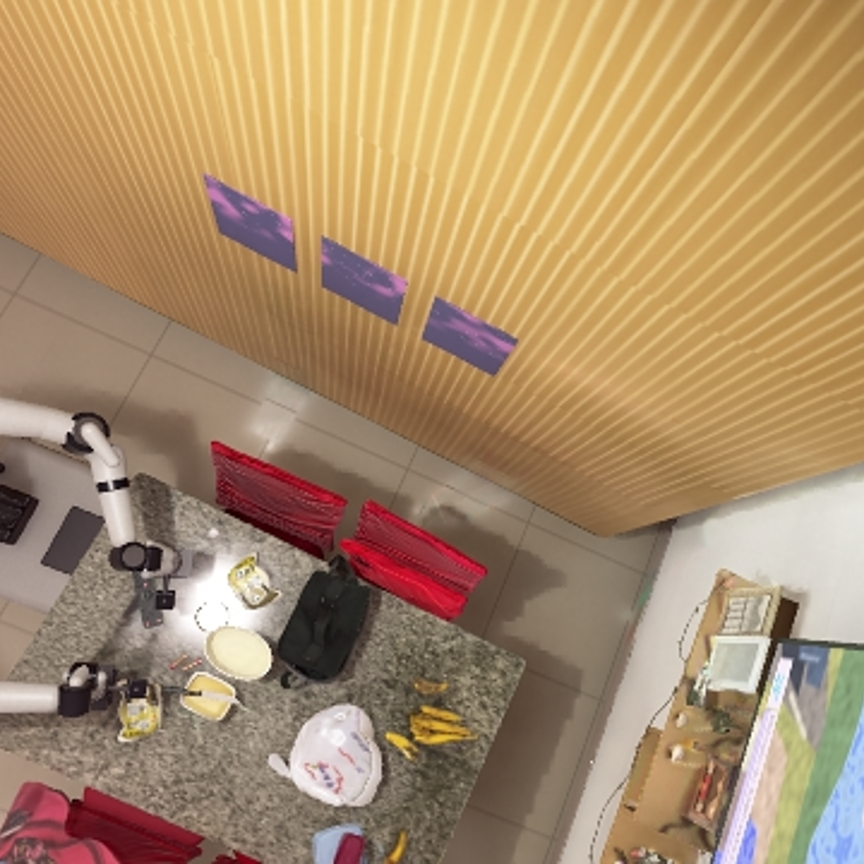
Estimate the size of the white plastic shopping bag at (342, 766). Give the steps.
Real span ~ 25.3 cm
Endpoints: (304, 725), (371, 796)
Span in the image = sqrt((371 - 304)**2 + (796 - 725)**2) = 98 px
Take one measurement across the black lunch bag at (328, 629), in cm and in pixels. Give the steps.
Real span ~ 18.4 cm
Endpoints: (292, 612), (357, 643)
Span in the image = sqrt((357 - 292)**2 + (643 - 612)**2) = 72 px
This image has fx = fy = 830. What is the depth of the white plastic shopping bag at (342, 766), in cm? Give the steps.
Depth = focal length * real span / span in the image = 830 * 25.3 / 98 = 214.3 cm
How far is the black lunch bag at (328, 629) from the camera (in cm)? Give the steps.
Depth = focal length * real span / span in the image = 830 * 18.4 / 72 = 212.1 cm
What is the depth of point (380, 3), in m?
1.047
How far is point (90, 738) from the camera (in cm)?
205.3
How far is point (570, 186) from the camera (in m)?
1.223
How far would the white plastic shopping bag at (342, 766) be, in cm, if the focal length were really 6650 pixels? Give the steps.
Depth = focal length * real span / span in the image = 6650 * 25.3 / 98 = 1716.8 cm
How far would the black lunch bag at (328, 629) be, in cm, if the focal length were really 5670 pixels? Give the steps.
Depth = focal length * real span / span in the image = 5670 * 18.4 / 72 = 1449.0 cm
